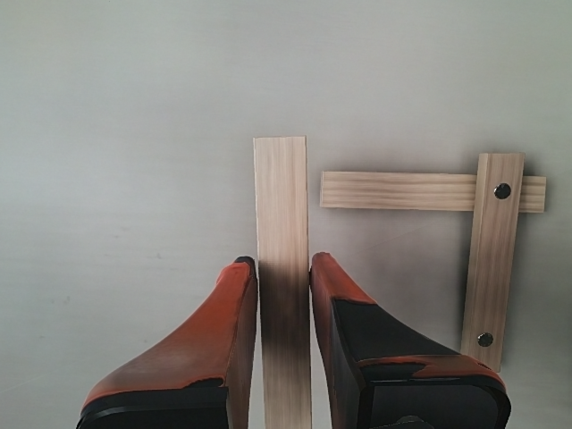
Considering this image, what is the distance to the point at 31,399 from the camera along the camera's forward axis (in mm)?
185

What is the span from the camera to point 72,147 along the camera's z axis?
0.578ft

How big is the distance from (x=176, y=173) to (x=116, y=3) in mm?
87

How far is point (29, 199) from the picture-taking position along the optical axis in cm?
17.8

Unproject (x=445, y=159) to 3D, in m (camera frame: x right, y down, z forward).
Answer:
(0.080, -0.028, 0.178)

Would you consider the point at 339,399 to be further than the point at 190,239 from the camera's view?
No

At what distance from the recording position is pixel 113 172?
177 mm

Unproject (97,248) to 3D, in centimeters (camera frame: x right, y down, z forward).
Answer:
(-9.5, 1.7, 18.0)

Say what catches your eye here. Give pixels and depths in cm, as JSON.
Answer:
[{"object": "plain pale wooden stick", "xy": [292, 323], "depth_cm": 12.4}, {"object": "plain light wooden stick", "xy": [394, 194], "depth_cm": 17.1}]

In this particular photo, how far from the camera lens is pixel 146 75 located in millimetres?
174

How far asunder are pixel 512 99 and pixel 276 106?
11.7cm

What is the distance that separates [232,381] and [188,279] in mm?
120

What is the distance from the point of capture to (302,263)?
0.397 feet

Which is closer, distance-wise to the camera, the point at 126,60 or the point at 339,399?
the point at 339,399

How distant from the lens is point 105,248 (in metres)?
0.180

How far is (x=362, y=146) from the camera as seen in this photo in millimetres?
177

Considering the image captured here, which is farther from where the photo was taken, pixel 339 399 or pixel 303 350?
pixel 303 350

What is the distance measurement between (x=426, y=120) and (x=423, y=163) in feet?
0.070
